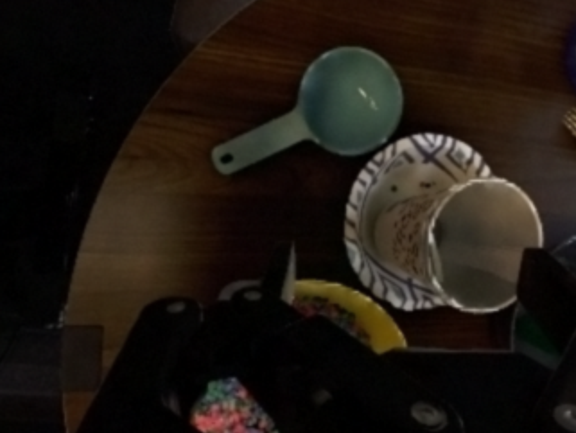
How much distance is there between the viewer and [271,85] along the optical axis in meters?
0.352

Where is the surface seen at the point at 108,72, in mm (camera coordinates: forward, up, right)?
(1362, 422, -502)

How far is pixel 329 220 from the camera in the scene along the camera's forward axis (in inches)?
14.30

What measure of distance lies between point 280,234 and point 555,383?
0.292 meters

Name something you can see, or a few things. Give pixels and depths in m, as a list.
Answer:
- paper cup [506,212]: 0.279 m
- teal scoop [361,92]: 0.353 m

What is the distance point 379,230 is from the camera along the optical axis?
35.0 centimetres

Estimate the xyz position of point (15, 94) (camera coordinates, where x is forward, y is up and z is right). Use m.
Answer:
(1.336, 0.340, -0.741)

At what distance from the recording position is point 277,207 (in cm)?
35.7

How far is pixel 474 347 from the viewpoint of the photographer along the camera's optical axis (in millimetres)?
387

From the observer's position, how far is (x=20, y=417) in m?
1.377

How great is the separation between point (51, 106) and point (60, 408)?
2.986 ft

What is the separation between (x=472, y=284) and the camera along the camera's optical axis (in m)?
0.292

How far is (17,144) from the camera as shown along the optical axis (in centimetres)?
134.2
